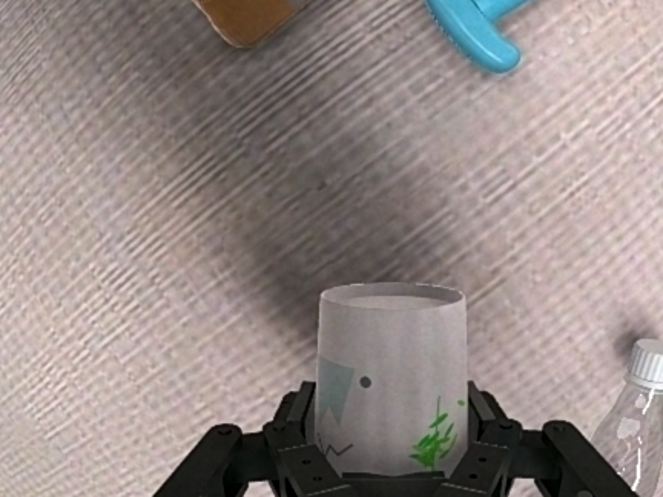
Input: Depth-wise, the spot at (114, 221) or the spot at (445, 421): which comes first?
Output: the spot at (445, 421)
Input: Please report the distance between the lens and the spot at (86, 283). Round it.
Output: approximately 29 cm
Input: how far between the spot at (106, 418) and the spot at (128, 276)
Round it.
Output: approximately 11 cm
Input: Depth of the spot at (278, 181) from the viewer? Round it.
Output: approximately 26 cm
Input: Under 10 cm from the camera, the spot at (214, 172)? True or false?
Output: false
